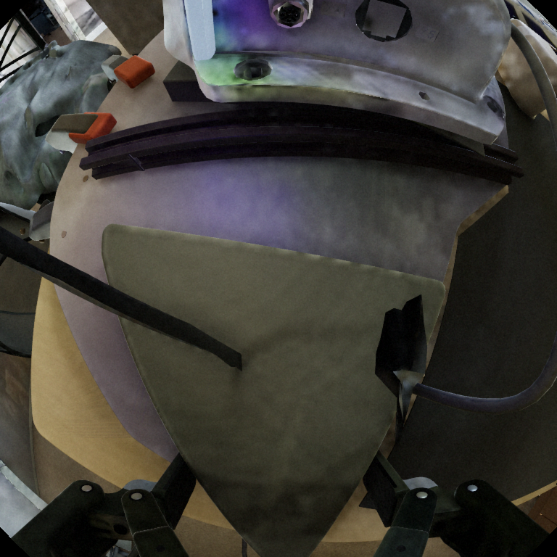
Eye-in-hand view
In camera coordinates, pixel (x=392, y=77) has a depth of 84 mm.
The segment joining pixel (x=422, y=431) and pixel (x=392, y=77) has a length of 195 mm.
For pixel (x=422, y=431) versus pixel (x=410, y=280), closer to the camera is pixel (x=410, y=280).
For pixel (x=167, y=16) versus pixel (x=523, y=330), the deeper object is pixel (x=523, y=330).
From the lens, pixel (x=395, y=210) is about 127 mm away.
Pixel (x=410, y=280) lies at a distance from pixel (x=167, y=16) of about 177 mm.
